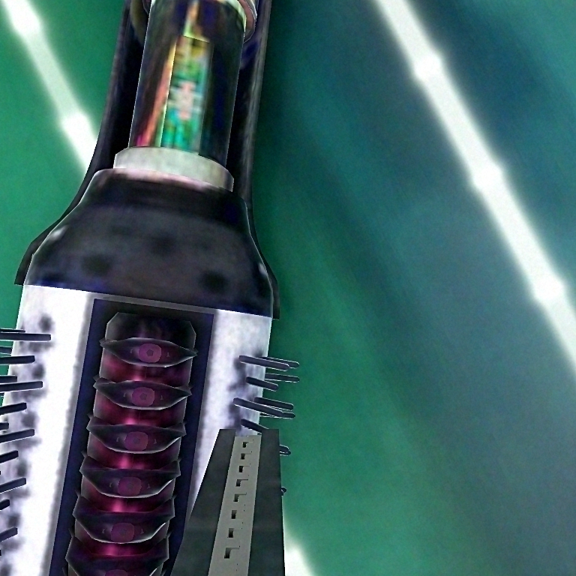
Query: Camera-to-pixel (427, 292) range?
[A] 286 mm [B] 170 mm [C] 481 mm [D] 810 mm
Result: B
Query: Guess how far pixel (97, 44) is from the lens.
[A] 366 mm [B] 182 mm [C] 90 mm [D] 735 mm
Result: B
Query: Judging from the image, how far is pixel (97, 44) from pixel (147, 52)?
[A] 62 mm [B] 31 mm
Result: A
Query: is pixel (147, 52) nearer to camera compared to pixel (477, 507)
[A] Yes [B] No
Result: A
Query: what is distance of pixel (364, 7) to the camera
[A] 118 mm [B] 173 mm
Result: B
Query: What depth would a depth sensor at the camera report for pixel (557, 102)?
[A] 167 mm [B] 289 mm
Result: A
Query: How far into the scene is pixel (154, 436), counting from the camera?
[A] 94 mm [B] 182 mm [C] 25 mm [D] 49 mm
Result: A
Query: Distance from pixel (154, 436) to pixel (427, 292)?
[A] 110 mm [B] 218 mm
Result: A
